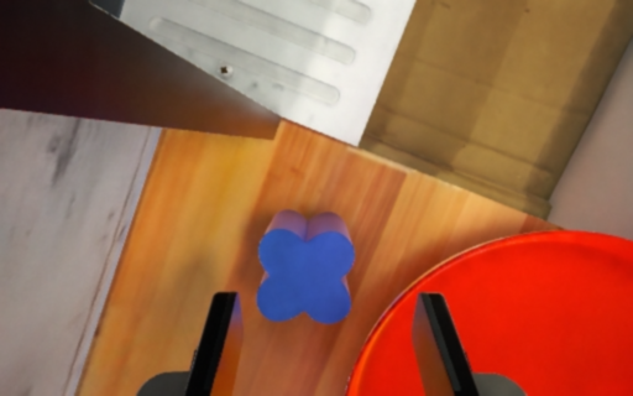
Give an estimate of the distance between the blue block located at x=317, y=288 and the point at x=397, y=208.
A) 3.8 cm
B) 5.9 cm
C) 2.5 cm
=> B) 5.9 cm
Looking at this photo, what's the depth of the blue block located at x=317, y=288?
A) 14.5 cm
B) 9.8 cm
C) 21.5 cm
=> A) 14.5 cm
Distance of the point at x=255, y=61 from the lens?
A) 8.2 cm
B) 79.2 cm
C) 37.1 cm
D) 17.4 cm
=> D) 17.4 cm
Camera-to-point at x=208, y=172 range?
A) 10.4 cm
B) 31.0 cm
C) 17.9 cm
=> C) 17.9 cm
Tell me the distance from the camera to the point at x=304, y=345.
A) 19.2 cm
B) 10.4 cm
=> A) 19.2 cm
How far does the point at x=317, y=230 lie from the point of view of this shot?
A) 4.9 cm
B) 14.9 cm
C) 8.5 cm
=> B) 14.9 cm
Given 7 cm, is the point at x=397, y=208 nearer the camera than that?
A) No
B) Yes
=> A) No
The point at x=140, y=6 is how far from the camera?
A) 16.9 cm
B) 8.6 cm
C) 65.4 cm
D) 33.3 cm
=> A) 16.9 cm
